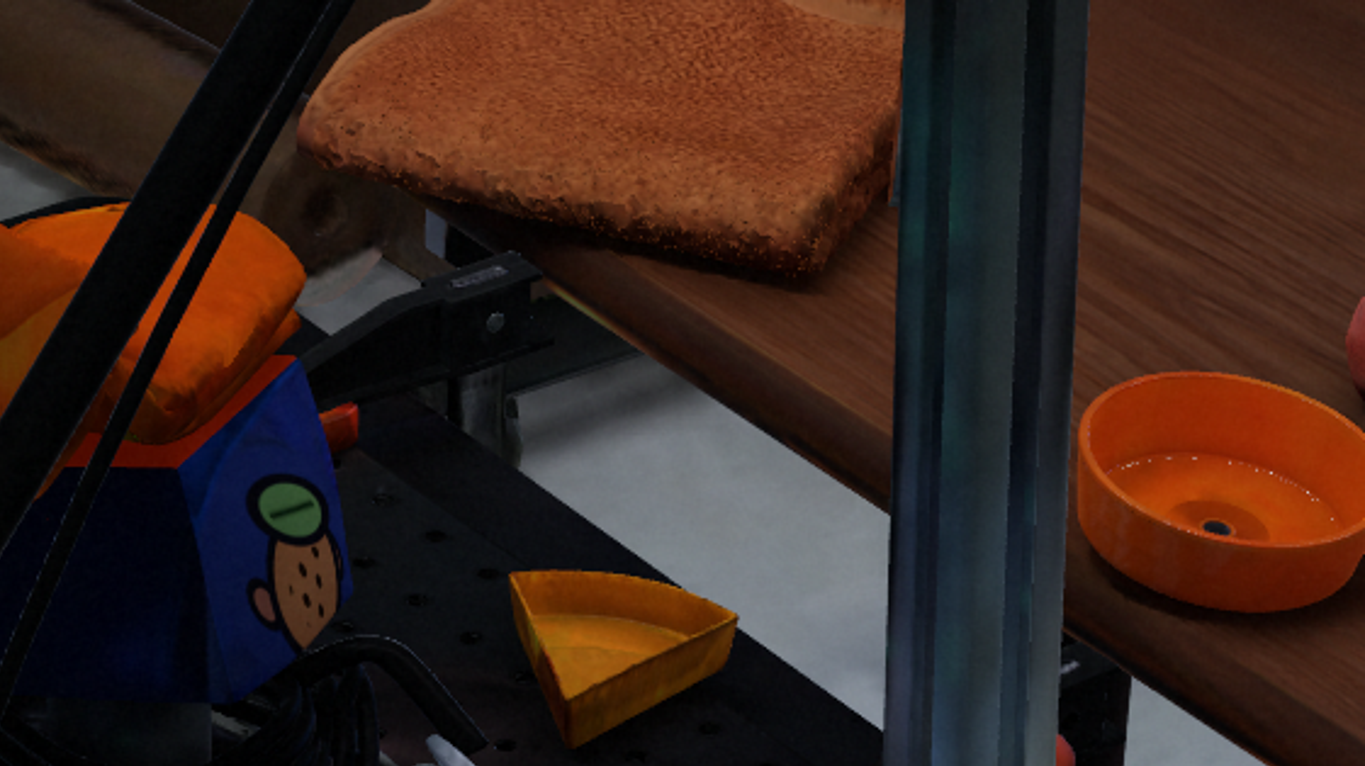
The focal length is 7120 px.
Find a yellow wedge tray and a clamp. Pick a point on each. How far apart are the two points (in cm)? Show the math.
Yellow wedge tray: pixel (609, 669), depth ≈ 195.7 cm
Clamp: pixel (475, 307), depth ≈ 208.0 cm
Offset across the image ≈ 11.2 cm
Depth offset = 208.0 - 195.7 = 12.3 cm
Distance = √(offset across the image² + depth offset²) = √(11.2² + 12.3²) = 16.6 cm
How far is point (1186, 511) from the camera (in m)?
2.015
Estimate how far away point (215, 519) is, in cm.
180.1
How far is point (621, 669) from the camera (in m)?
1.932
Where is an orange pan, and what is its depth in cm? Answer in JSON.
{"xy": [1188, 477], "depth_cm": 203.0}
